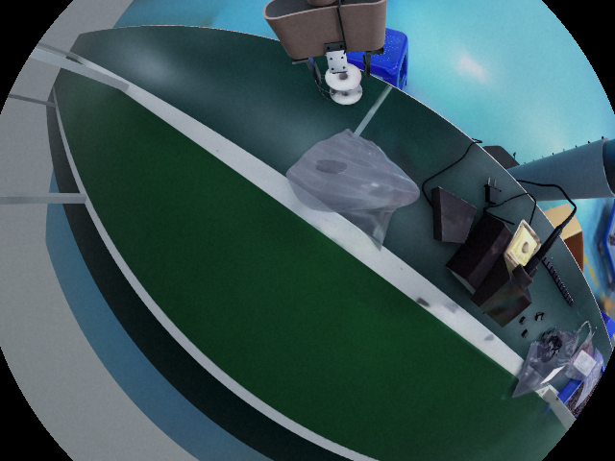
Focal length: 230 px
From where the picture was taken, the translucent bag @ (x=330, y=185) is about 401 mm away.
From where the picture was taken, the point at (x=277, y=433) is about 526 mm away.
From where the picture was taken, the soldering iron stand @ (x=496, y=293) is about 234 mm away.
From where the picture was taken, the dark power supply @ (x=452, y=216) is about 340 mm away.
